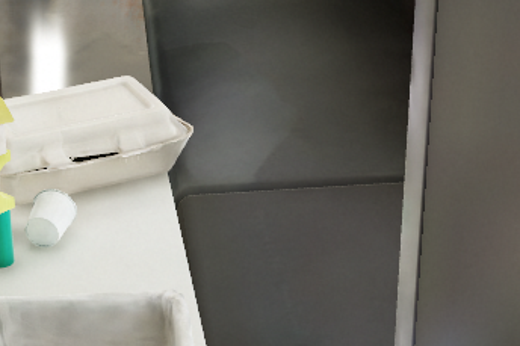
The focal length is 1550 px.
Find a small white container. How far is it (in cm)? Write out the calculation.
Position in the image: (47, 210)
Edge pixels: (29, 240), (66, 194)
Size in pixels = sqrt((66 - 29)**2 + (240 - 194)**2) = 59 px
True size ~ 6.1 cm
Depth = focal length * true size / size in pixels = 1550 * 6.1 / 59 = 160.3 cm
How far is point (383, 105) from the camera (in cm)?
254.8
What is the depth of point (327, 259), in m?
2.094
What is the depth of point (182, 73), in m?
2.692
